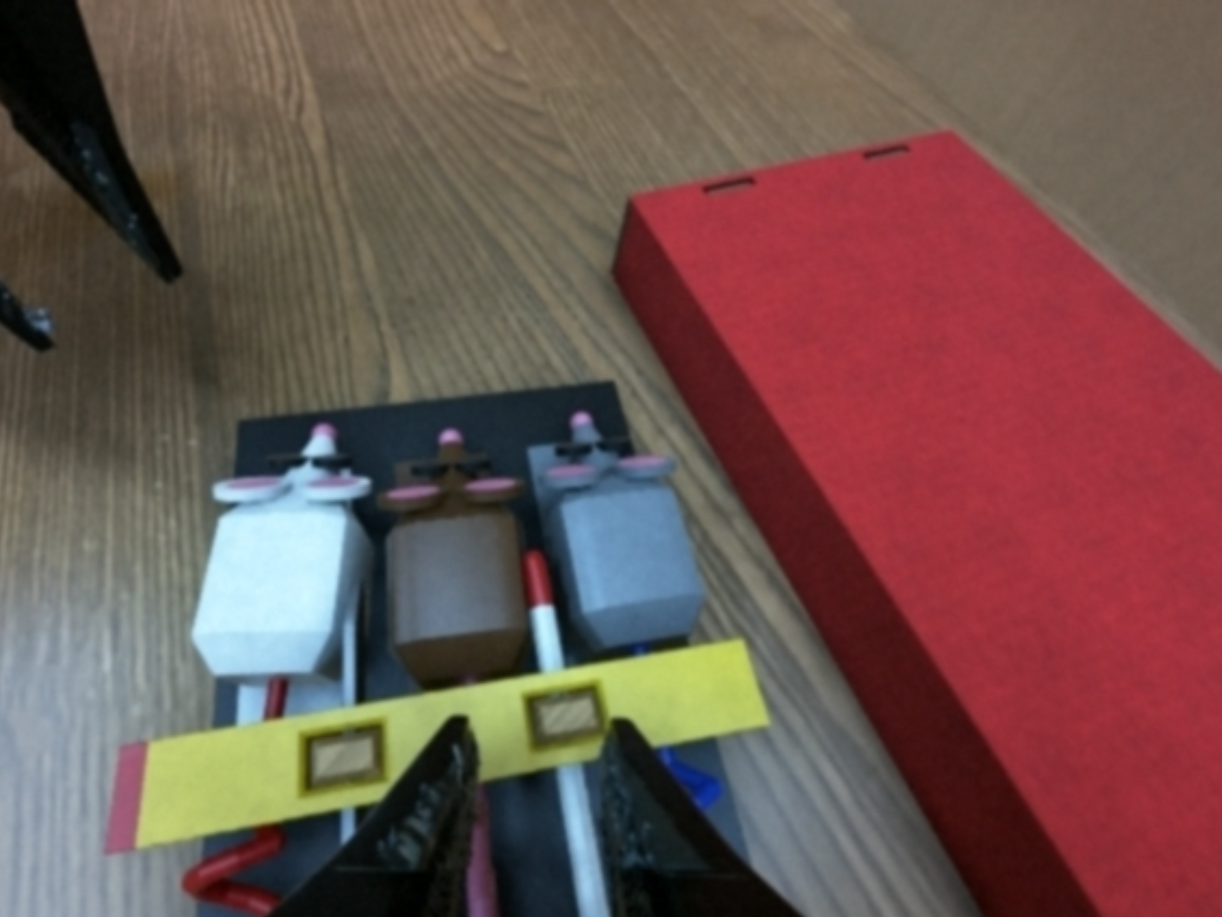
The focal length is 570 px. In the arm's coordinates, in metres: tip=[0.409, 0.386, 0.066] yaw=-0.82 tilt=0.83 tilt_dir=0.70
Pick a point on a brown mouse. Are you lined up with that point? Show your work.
Brown mouse: at (450, 539)
Going straight down, the gripper lands at: (529, 753)
Offset right in the picture ≈ -0.024 m
Offset up in the picture ≈ 0.052 m
Picture right, in the arm's axes = (cos(yaw), sin(yaw)) = (cos(-0.82), sin(-0.82)) = (0.682, -0.731)
Picture up, in the arm's axes = (-sin(yaw), cos(yaw)) = (0.731, 0.682)
Move = offset right × picture right + offset up × picture up = -0.024 × (0.682, -0.731) + 0.052 × (0.731, 0.682) = (0.022, 0.053) m
Target = tip + move = (0.409, 0.386) + (0.022, 0.053) = (0.431, 0.439) m
Distance to move = √(0.022² + 0.053²) = 0.057 m
Lined up (within 0.02 m)? 0.057 ≥ 0.02, so no
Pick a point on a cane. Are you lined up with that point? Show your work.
Cane: at (587, 866)
Going straight down, the gripper lands at: (529, 753)
Offset right in the picture ≈ 0.013 m
Offset up in the picture ≈ -0.021 m
Picture right, in the arm's axes = (cos(yaw), sin(yaw)) = (cos(-0.82), sin(-0.82)) = (0.682, -0.731)
Picture up, in the arm's axes = (-sin(yaw), cos(yaw)) = (0.731, 0.682)
Move = offset right × picture right + offset up × picture up = 0.013 × (0.682, -0.731) + (-0.021) × (0.731, 0.682) = (-0.006, -0.024) m
Target = tip + move = (0.409, 0.386) + (-0.006, -0.024) = (0.403, 0.362) m
Distance to move = √((-0.006)² + (-0.024)²) = 0.025 m
Lined up (within 0.02 m)? 0.025 ≥ 0.02, so no
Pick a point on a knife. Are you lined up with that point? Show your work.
Knife: at (351, 695)
Going straight down, the gripper lands at: (529, 753)
Offset right in the picture ≈ -0.043 m
Offset up in the picture ≈ 0.011 m
Picture right, in the arm's axes = (cos(yaw), sin(yaw)) = (cos(-0.82), sin(-0.82)) = (0.682, -0.731)
Picture up, in the arm's axes = (-sin(yaw), cos(yaw)) = (0.731, 0.682)
Move = offset right × picture right + offset up × picture up = -0.043 × (0.682, -0.731) + 0.011 × (0.731, 0.682) = (-0.021, 0.039) m
Target = tip + move = (0.409, 0.386) + (-0.021, 0.039) = (0.388, 0.425) m
Distance to move = √((-0.021)² + 0.039²) = 0.044 m
Lined up (within 0.02 m)? 0.044 ≥ 0.02, so no
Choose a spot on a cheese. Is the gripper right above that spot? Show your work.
Cheese: at (271, 788)
Going straight down, the gripper lands at: (529, 753)
Offset right in the picture ≈ -0.055 m
Offset up in the picture ≈ -0.008 m
Picture right, in the arm's axes = (cos(yaw), sin(yaw)) = (cos(-0.82), sin(-0.82)) = (0.682, -0.731)
Picture up, in the arm's axes = (-sin(yaw), cos(yaw)) = (0.731, 0.682)
Move = offset right × picture right + offset up × picture up = -0.055 × (0.682, -0.731) + (-0.008) × (0.731, 0.682) = (-0.043, 0.035) m
Target = tip + move = (0.409, 0.386) + (-0.043, 0.035) = (0.366, 0.421) m
Distance to move = √((-0.043)² + 0.035²) = 0.055 m
Lined up (within 0.02 m)? 0.055 ≥ 0.02, so no
